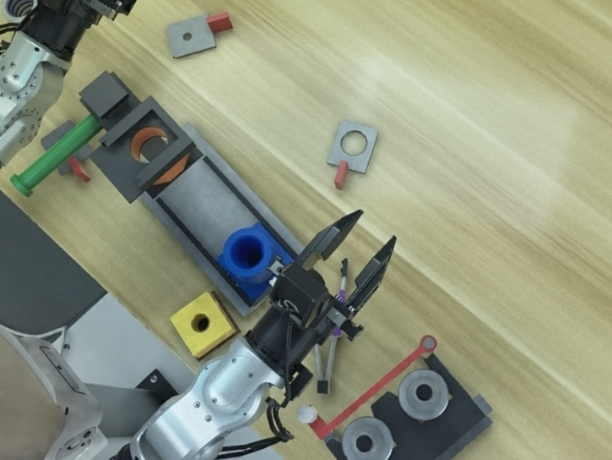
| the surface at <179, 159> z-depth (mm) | 658 |
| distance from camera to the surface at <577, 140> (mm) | 802 |
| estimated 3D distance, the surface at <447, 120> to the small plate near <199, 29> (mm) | 307 |
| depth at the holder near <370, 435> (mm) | 621 |
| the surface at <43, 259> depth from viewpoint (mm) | 1649 |
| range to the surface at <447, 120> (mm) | 827 |
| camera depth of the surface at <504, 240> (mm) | 787 |
